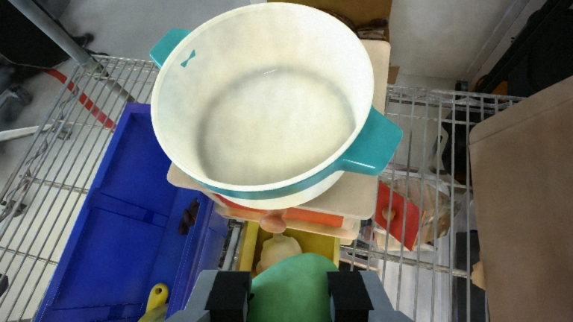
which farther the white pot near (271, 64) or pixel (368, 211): The white pot near (271, 64).
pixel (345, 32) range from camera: 170 mm.
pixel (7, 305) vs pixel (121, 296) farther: Pixel (7, 305).
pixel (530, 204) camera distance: 322 mm.
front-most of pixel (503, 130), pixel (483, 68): Pixel (503, 130).
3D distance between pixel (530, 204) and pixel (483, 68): 1079 mm.
